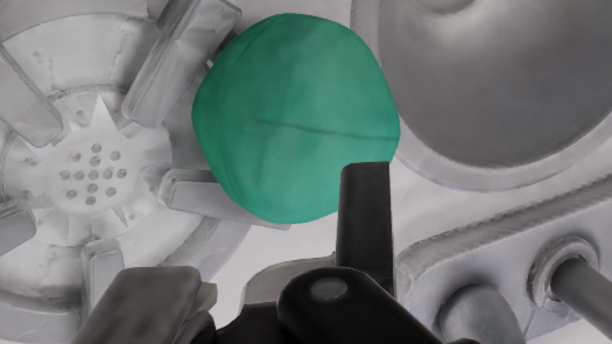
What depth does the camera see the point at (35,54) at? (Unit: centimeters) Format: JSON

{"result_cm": 33.5}

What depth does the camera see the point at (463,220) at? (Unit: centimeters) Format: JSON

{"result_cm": 44.6}

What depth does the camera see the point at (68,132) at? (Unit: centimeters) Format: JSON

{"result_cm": 34.2}

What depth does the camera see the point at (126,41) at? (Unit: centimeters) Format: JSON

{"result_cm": 34.6}

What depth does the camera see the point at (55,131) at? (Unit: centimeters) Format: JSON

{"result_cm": 32.6}

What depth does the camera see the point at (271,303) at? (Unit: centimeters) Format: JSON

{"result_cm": 13.1}

